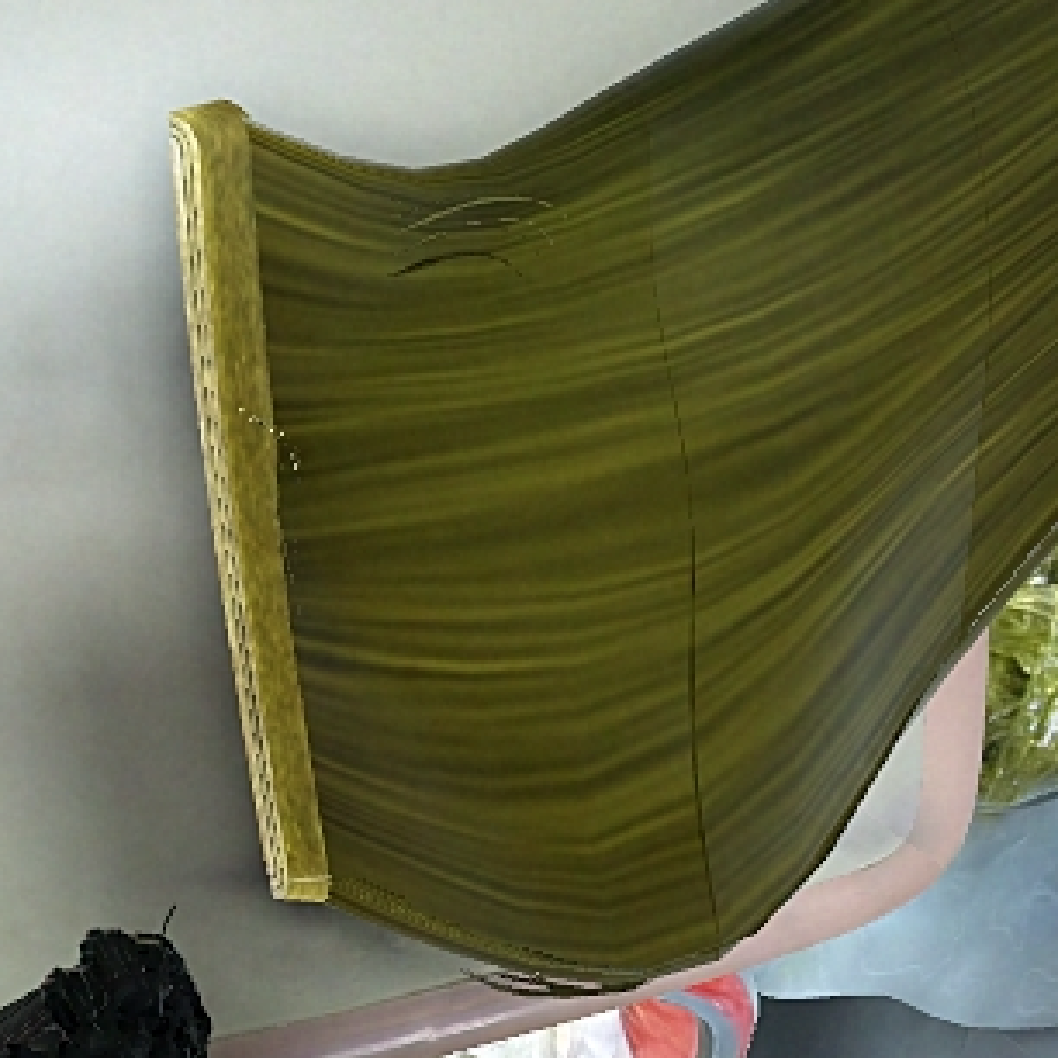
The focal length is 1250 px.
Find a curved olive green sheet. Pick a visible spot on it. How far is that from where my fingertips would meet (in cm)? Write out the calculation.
Where the fingertips would meet: pixel (648, 1004), depth ≈ 9.8 cm
Curved olive green sheet: pixel (492, 478), depth ≈ 17.0 cm
Ahead = object depth − fingertip depth = 17.0 − 9.8 = 7.2 cm
Right of the fingertips ≈ -2.1 cm
Down from the fingertips ≈ -4.9 cm
Straight-line distance = √(ahead² + right² + down²) = √(7.2² + (-2.1)² + (-4.9)²) = 9.0 cm
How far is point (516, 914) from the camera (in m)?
0.172
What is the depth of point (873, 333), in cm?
18.2
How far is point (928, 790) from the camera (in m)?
0.290
